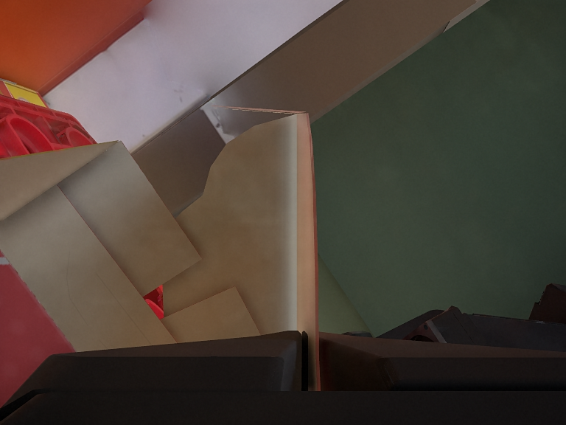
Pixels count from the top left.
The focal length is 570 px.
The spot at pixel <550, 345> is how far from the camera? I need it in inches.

Around 16 in

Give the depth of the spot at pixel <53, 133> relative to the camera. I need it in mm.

Around 377 mm

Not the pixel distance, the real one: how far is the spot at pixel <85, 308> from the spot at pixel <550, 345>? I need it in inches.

Around 13 in

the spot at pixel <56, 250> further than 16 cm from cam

Yes

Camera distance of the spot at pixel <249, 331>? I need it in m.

Around 0.22 m

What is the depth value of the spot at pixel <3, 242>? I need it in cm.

Around 21 cm

